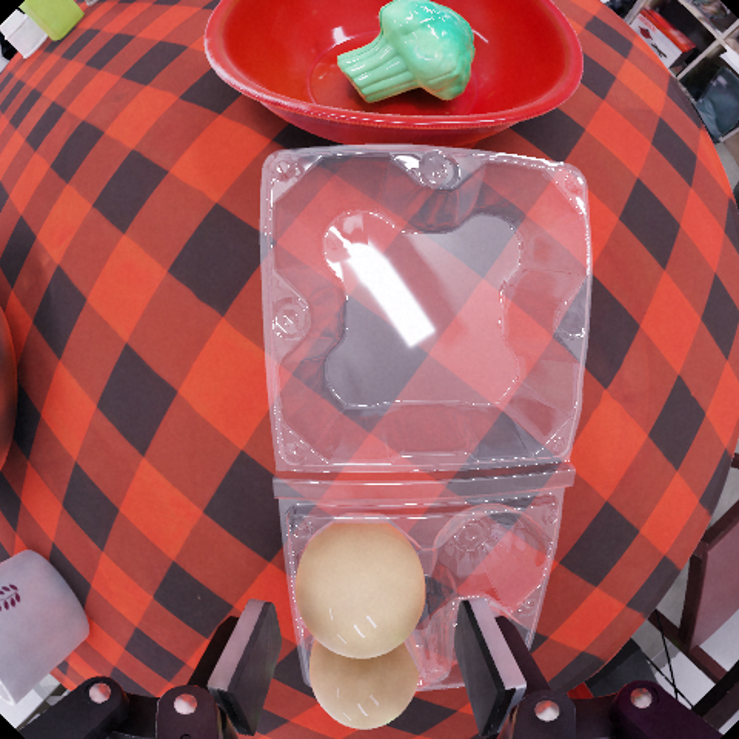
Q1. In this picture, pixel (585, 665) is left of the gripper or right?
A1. right

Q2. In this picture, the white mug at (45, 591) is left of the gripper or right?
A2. left

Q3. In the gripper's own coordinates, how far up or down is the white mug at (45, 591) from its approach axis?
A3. down: 75 millimetres

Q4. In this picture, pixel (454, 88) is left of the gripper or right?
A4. right

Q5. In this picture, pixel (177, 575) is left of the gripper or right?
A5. left

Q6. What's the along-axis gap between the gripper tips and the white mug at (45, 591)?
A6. 33 millimetres

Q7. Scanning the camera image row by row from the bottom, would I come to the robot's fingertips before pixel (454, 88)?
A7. yes

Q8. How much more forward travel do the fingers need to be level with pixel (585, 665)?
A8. 53 millimetres

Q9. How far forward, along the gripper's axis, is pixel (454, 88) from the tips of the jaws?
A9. 41 millimetres

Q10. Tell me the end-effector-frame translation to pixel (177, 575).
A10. left: 103 millimetres, down: 39 millimetres, forward: 56 millimetres

